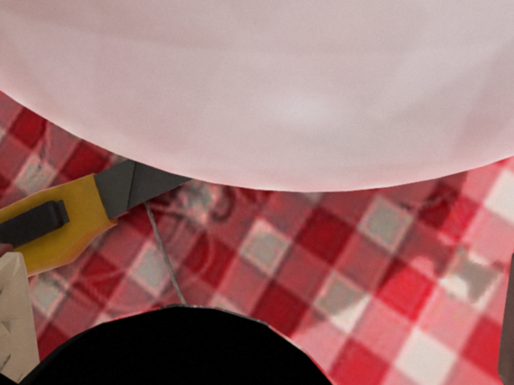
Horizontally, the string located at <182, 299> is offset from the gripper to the left.
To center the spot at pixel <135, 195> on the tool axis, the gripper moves 59 millimetres to the left and 28 millimetres down.
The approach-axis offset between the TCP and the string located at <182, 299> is 113 millimetres.
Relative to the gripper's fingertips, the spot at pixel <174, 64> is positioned 14 millimetres to the left, 39 millimetres up and 5 millimetres forward.
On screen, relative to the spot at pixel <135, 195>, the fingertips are lower.
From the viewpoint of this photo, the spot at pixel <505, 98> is 91 millimetres away.
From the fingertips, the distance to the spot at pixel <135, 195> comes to 148 millimetres.
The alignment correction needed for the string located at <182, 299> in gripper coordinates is 38 millimetres to the left and 64 millimetres down.
